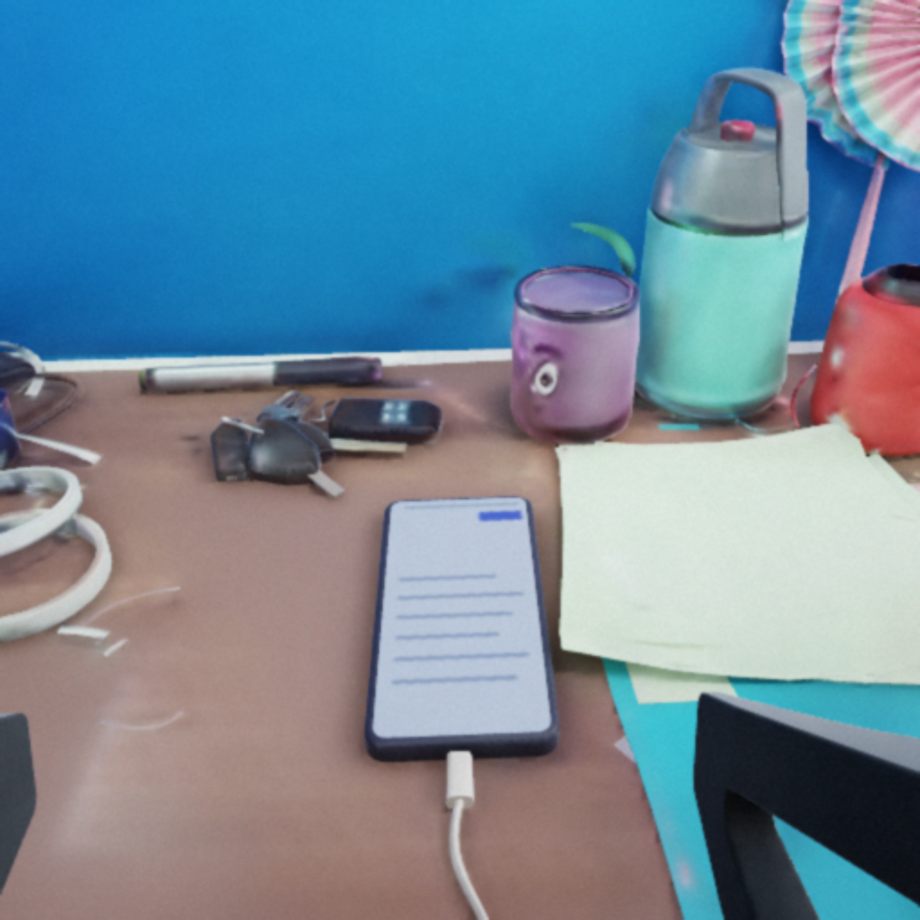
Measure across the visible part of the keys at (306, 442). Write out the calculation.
Actual size ≈ 9.4 cm
Edges: (214, 429), (377, 452)
Size in the image = sqrt((377 - 214)^2 + (452 - 429)^2) = 165 px
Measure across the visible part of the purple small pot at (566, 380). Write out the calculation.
Actual size ≈ 6.9 cm
Edges: (512, 372), (633, 375)
Size in the image = sqrt((633 - 512)^2 + (375 - 372)^2) = 121 px
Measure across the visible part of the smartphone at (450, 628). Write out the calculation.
Actual size ≈ 7.5 cm
Edges: (373, 631), (547, 625)
Size in the image = sqrt((547 - 373)^2 + (631 - 625)^2) = 174 px
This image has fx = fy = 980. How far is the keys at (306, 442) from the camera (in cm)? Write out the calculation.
Depth = focal length * actual size / size in the image = 980 * 9.4 / 165 = 55.8 cm
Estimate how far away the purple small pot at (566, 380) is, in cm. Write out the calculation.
Depth = focal length * actual size / size in the image = 980 * 6.9 / 121 = 55.9 cm
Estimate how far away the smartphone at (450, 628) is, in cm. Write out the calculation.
Depth = focal length * actual size / size in the image = 980 * 7.5 / 174 = 42.2 cm
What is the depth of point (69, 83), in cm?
57.1
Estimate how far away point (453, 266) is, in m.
0.636
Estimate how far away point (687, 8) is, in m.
0.553
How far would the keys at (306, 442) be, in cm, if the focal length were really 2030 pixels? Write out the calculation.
Depth = focal length * actual size / size in the image = 2030 * 9.4 / 165 = 115.6 cm
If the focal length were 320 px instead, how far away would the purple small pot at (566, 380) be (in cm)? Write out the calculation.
Depth = focal length * actual size / size in the image = 320 * 6.9 / 121 = 18.2 cm
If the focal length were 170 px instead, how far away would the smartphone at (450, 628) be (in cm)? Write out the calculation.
Depth = focal length * actual size / size in the image = 170 * 7.5 / 174 = 7.3 cm
